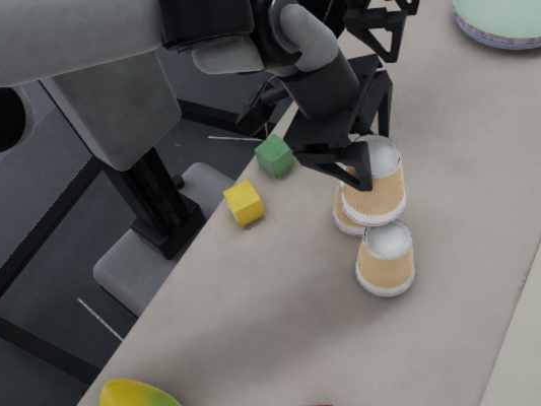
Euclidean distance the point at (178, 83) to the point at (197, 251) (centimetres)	147.4
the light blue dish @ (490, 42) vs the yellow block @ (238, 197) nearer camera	yellow block
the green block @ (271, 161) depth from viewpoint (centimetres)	67.4
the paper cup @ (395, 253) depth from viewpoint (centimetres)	53.2
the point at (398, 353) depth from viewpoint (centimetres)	55.1
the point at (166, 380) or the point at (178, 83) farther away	point at (178, 83)
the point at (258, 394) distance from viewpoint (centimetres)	55.0
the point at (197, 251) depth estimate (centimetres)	66.1
